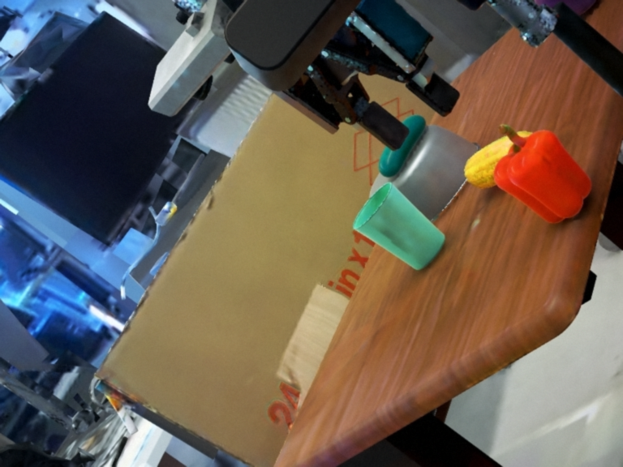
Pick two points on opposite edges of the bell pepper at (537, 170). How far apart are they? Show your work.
True size ≈ 4.8 cm
Endpoints: (517, 198), (559, 140)
Size in pixels = sqrt((559 - 517)^2 + (198 - 140)^2) = 72 px
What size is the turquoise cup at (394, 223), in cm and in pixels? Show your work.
True size ≈ 7.8 cm
Endpoints: (367, 201), (435, 256)
Size in pixels = sqrt((435 - 367)^2 + (256 - 201)^2) = 87 px
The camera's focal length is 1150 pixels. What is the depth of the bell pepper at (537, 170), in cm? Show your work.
Depth = focal length * true size / size in pixels = 1150 * 4.8 / 72 = 76.7 cm
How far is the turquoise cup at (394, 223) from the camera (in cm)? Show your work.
Depth = focal length * true size / size in pixels = 1150 * 7.8 / 87 = 103.1 cm
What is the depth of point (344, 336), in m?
1.04
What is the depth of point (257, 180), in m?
1.19
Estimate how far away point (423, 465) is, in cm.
92.2
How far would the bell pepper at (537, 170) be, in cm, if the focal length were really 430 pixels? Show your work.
Depth = focal length * true size / size in pixels = 430 * 4.8 / 72 = 28.7 cm
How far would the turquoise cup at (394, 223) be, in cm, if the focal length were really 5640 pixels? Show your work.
Depth = focal length * true size / size in pixels = 5640 * 7.8 / 87 = 505.7 cm
